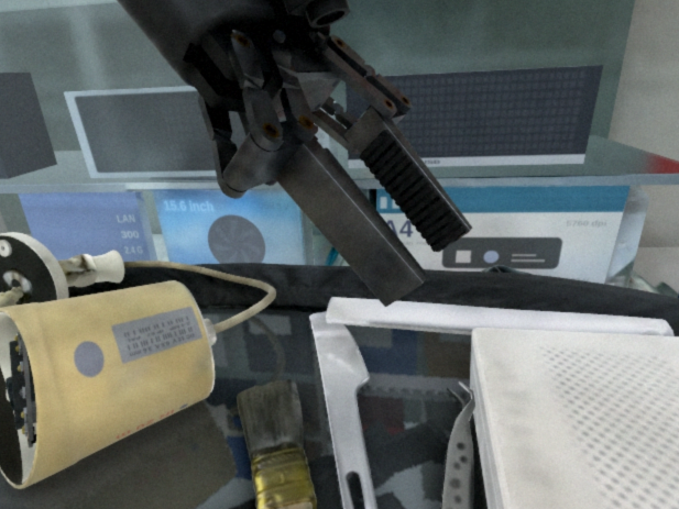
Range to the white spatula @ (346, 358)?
0.225 m.

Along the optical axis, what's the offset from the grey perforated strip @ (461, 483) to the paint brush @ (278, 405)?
0.033 m.

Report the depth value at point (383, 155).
0.206 m.

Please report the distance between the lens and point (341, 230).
0.161 m.

